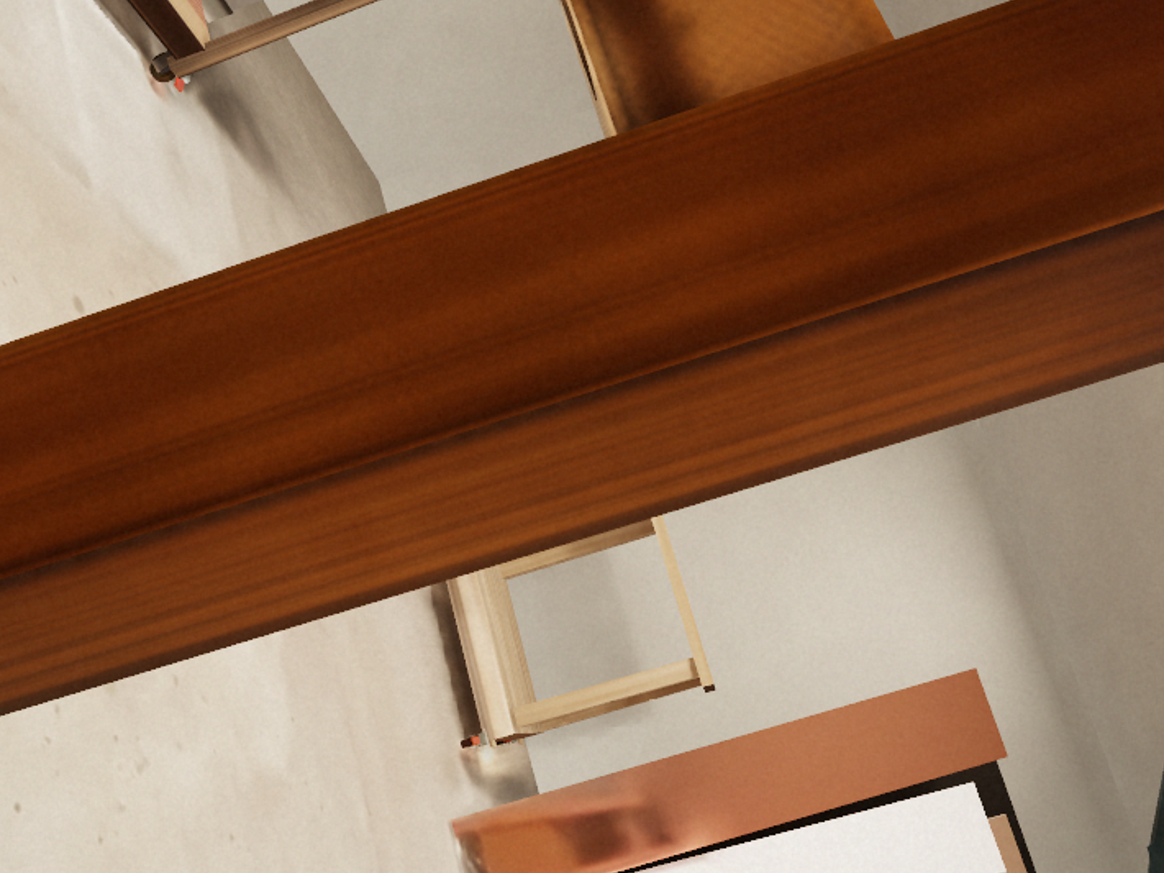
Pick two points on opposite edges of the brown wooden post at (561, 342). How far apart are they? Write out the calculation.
True span: about 5.9 cm
Edge pixels: (504, 174), (624, 526)
Span in pixels = sqrt((624 - 504)^2 + (526 - 174)^2) = 372 px
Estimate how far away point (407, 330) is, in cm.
15.4
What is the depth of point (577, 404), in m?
0.145
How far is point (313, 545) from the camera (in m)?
0.163
